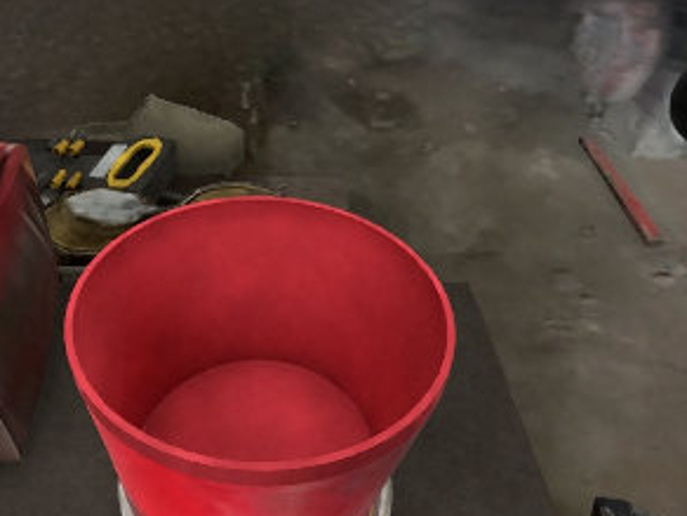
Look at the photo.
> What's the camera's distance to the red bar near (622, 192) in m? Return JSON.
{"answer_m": 1.78}
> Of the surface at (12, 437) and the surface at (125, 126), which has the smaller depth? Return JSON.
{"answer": "surface at (12, 437)"}
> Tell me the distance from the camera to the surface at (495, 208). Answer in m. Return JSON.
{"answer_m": 1.71}
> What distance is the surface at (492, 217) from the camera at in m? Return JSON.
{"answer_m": 1.68}
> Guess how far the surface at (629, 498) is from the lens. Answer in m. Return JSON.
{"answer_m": 1.05}
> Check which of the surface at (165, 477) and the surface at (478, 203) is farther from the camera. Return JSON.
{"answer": "surface at (478, 203)"}
